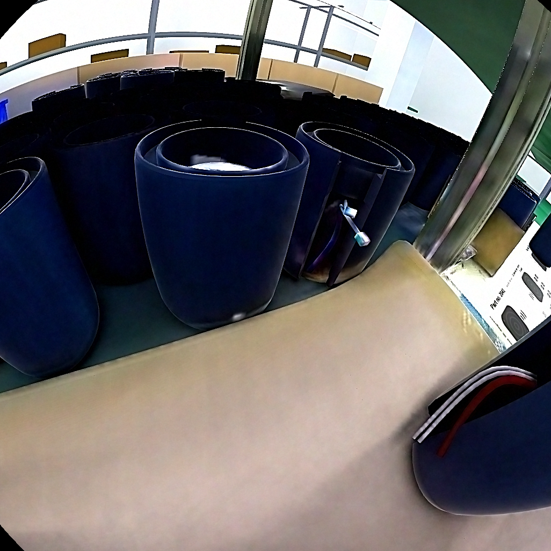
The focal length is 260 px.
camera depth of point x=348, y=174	5.8 inches
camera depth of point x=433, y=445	3.7 inches
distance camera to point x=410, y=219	13.4 inches
